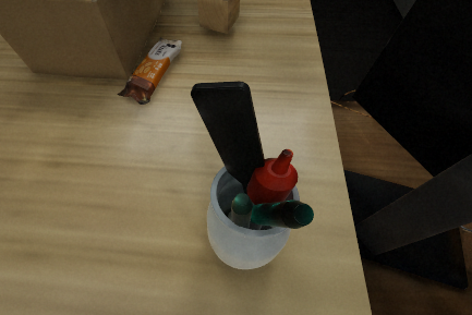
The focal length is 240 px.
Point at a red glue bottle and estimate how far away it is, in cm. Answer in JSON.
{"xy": [267, 185], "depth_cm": 13.6}
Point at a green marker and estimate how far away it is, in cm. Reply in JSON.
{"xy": [287, 217], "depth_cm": 10.5}
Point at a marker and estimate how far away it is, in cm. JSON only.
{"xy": [241, 205], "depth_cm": 11.7}
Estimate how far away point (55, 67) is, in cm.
35.1
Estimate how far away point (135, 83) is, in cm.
33.2
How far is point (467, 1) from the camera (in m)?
0.30
